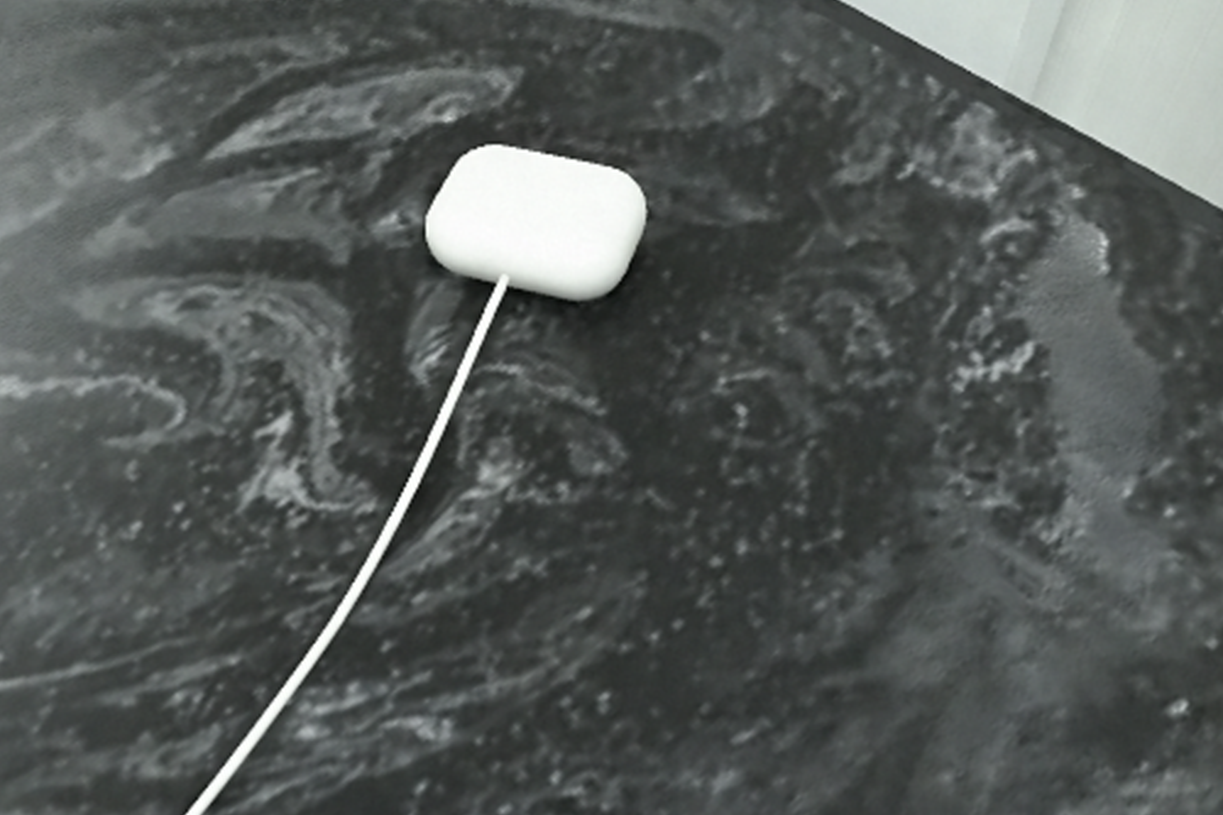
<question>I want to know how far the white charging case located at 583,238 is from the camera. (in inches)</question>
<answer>11.8 inches</answer>
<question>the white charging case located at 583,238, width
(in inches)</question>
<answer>2.3 inches</answer>
